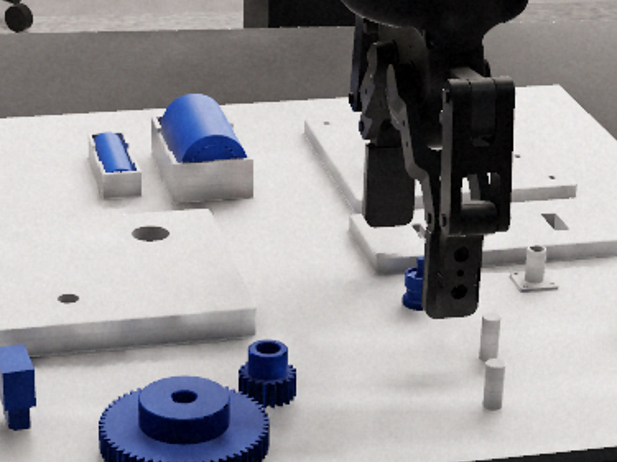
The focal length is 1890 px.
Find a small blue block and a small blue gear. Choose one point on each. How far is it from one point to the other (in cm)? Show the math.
Small blue block: at (17, 382), depth ≈ 69.5 cm
Small blue gear: at (278, 377), depth ≈ 72.5 cm
Offset across the image ≈ 9.6 cm
Depth offset = 72.5 − 69.5 = 3.0 cm
Distance = √(offset across the image² + depth offset²) = √(9.6² + 3.0²) = 10.1 cm
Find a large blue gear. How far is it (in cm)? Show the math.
Location: (134, 443)
Opposite edges: (98, 432), (269, 432)
Size in the image = 269 − 98 = 171 px
Real size ≈ 6.2 cm
Depth = focal length × real size ÷ size in the image = 1890 × 6.2 ÷ 171 = 68.5 cm
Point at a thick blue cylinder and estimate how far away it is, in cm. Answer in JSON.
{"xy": [188, 127], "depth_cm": 90.6}
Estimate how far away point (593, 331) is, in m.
0.790
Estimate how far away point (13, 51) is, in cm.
111.0
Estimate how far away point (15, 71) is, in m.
1.080
